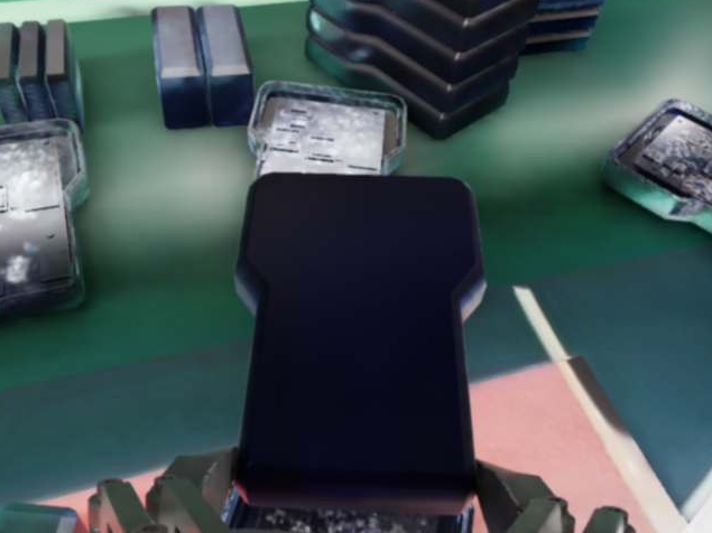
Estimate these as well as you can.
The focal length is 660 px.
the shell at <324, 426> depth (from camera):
21.5 cm.
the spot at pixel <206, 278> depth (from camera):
38.9 cm.
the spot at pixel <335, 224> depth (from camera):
27.1 cm.
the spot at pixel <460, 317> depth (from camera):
24.9 cm.
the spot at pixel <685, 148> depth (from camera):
47.9 cm.
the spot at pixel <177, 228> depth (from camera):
41.1 cm.
